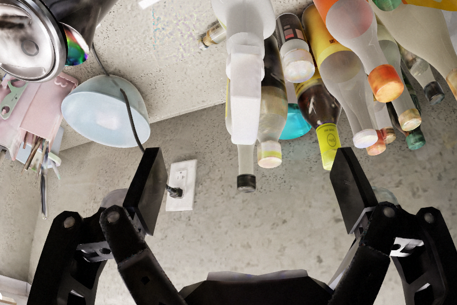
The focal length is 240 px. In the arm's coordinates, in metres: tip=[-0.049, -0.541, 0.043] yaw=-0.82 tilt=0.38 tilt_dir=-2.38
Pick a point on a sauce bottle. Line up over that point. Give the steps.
Sauce bottle: at (354, 13)
Where the gripper would land: (246, 63)
Gap right in the image ≈ 0.124 m
Gap up in the image ≈ -0.009 m (as if seen from straight overhead; perspective puts the point's pixel above the landing spot)
Image right, in the arm's axes = (cos(yaw), sin(yaw)) = (cos(-0.82), sin(-0.82)) = (0.682, -0.731)
Image up, in the arm's axes = (-sin(yaw), cos(yaw)) = (0.731, 0.682)
Move = gap right · image right + gap up · image up = 0.124 · (0.682, -0.731) + (-0.009) · (0.731, 0.682) = (0.078, -0.097) m
New position = tip + move = (-0.049, -0.541) + (0.078, -0.097) = (0.029, -0.638) m
Distance to move = √(0.078² + (-0.097)²) = 0.124 m
Already lined up (within 0.02 m)? 0.124 ≥ 0.02, so no
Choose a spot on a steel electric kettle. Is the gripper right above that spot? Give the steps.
Steel electric kettle: at (17, 7)
Where the gripper would land: (246, 63)
Gap right in the image ≈ -0.178 m
Gap up in the image ≈ 0.065 m
Image right, in the arm's axes = (cos(yaw), sin(yaw)) = (cos(-0.82), sin(-0.82)) = (0.682, -0.731)
Image up, in the arm's axes = (-sin(yaw), cos(yaw)) = (0.731, 0.682)
Move = gap right · image right + gap up · image up = -0.178 · (0.682, -0.731) + 0.065 · (0.731, 0.682) = (-0.074, 0.174) m
New position = tip + move = (-0.049, -0.541) + (-0.074, 0.174) = (-0.123, -0.367) m
Distance to move = √((-0.074)² + 0.174²) = 0.189 m
Lined up (within 0.02 m)? 0.189 ≥ 0.02, so no
